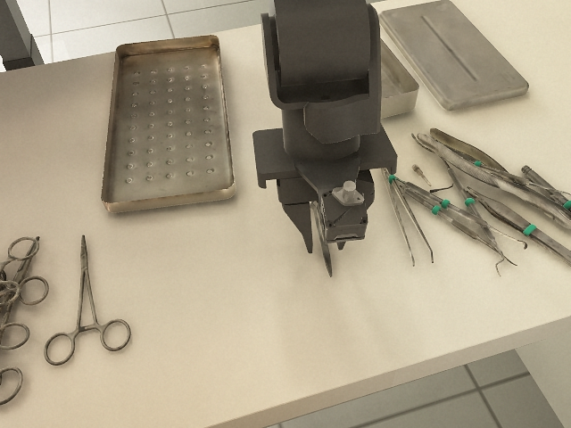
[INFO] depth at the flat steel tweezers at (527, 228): 49.3 cm
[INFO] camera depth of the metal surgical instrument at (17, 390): 41.1 cm
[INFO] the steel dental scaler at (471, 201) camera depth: 51.4 cm
